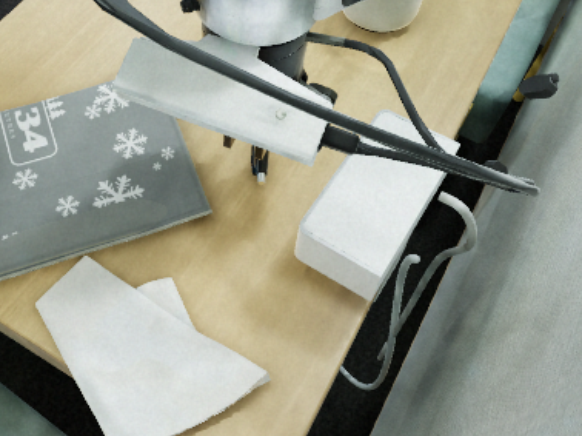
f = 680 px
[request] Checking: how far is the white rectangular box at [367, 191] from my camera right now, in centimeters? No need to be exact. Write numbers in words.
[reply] fifty-three centimetres
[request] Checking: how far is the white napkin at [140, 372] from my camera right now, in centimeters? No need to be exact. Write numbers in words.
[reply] fifty centimetres
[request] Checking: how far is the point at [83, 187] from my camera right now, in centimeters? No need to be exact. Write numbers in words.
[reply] fifty-nine centimetres
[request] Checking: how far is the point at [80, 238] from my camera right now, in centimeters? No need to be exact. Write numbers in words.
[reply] fifty-seven centimetres
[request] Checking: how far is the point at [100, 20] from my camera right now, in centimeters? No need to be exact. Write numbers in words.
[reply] seventy-one centimetres
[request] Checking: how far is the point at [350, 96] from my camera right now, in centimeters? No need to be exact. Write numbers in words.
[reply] sixty-eight centimetres
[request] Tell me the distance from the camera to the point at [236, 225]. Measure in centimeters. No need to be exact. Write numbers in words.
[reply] fifty-nine centimetres
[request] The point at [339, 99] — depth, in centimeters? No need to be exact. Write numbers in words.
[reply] sixty-eight centimetres
